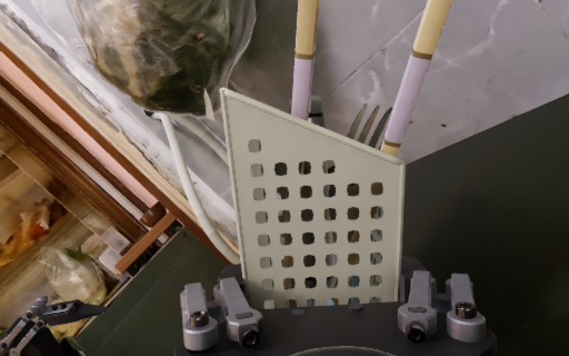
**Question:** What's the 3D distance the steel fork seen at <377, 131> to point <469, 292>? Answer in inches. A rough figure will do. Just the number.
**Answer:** 3

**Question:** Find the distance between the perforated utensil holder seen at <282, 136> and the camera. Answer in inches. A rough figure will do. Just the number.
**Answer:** 7

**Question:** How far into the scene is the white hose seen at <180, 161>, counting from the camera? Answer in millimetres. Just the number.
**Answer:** 688

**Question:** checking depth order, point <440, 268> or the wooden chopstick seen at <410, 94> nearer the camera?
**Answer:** wooden chopstick seen at <410, 94>

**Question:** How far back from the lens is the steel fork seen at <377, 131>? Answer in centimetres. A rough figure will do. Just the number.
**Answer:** 18

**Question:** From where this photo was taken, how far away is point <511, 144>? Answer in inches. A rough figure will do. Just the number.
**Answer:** 14

